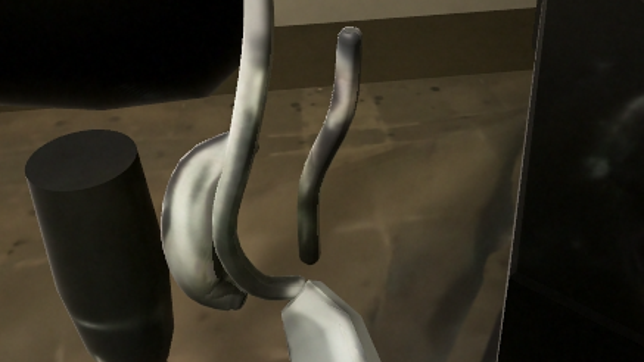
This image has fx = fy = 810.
Operator: Can you tell how much farther the camera is from the point at (435, 137) than from the point at (320, 177)?
[a] 0.67 m
[b] 0.37 m
[c] 1.22 m
[d] 2.23 m
Robot: [c] 1.22 m
Operator: What's the camera depth reading for the point at (447, 105)?
[a] 5.76 m
[b] 3.01 m
[c] 11.04 m
[d] 1.57 m
Robot: [d] 1.57 m
Operator: I'd like the distance from the camera to the point at (182, 59).
[a] 0.24 m
[b] 0.44 m
Robot: [a] 0.24 m
Operator: Using depth, how far is the point at (507, 102) from the point at (100, 118)?
[a] 0.79 m
[b] 0.41 m
Robot: [a] 0.79 m
Operator: Compute the depth of the point at (507, 102) in camera coordinates.
[a] 0.91 m
[b] 2.71 m
[c] 1.57 m
Robot: [c] 1.57 m
Operator: Which has the larger distance to the camera, the point at (100, 118) or the point at (618, 56)?
[a] the point at (100, 118)
[b] the point at (618, 56)
Robot: [a] the point at (100, 118)
